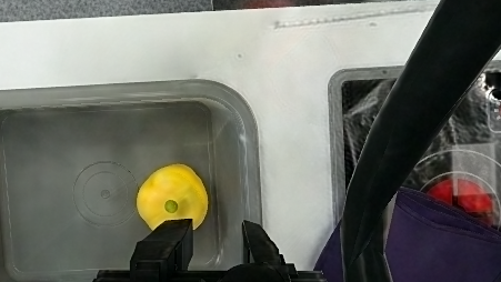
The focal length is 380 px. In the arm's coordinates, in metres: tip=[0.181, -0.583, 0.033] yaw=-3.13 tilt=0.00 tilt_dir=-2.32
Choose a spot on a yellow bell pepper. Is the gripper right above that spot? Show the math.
Yellow bell pepper: pixel (179, 195)
Where the gripper would land: (218, 182)
Error right in the picture ≈ -0.027 m
Error up in the picture ≈ 0.004 m
Picture right, in the arm's axes = (cos(yaw), sin(yaw)) = (cos(-3.13), sin(-3.13)) = (-1.000, -0.012)
Picture up, in the arm's axes = (-sin(yaw), cos(yaw)) = (0.012, -1.000)
Move = error right · picture right + error up · picture up = -0.027 · (-1.000, -0.012) + 0.004 · (0.012, -1.000) = (0.027, -0.004) m
New position = tip + move = (0.181, -0.583) + (0.027, -0.004) = (0.208, -0.587) m
Length of the move = √(0.027² + (-0.004)²) = 0.027 m
Lined up (within 0.02 m)? 0.027 ≥ 0.02, so no
